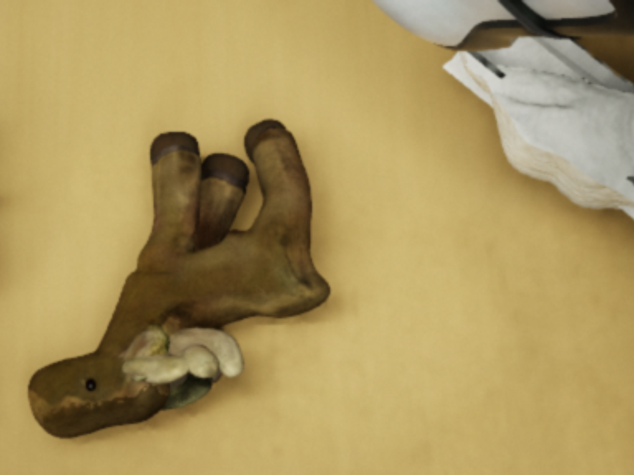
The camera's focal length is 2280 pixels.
Question: How far is the brown plush animal near 142,357 from where the picture was taken?
Options: 0.30 m | 1.19 m | 0.60 m
Answer: 1.19 m

Question: How far is point 339,78 from where the picture was taken?
Options: 1.34 m | 2.56 m
Answer: 1.34 m

Question: How far is point 631,33 from where the picture was taken?
Options: 1.69 m | 0.82 m
Answer: 0.82 m

Question: How far is point 456,474 from where the picture was taken?
Options: 0.63 m | 1.22 m
Answer: 1.22 m

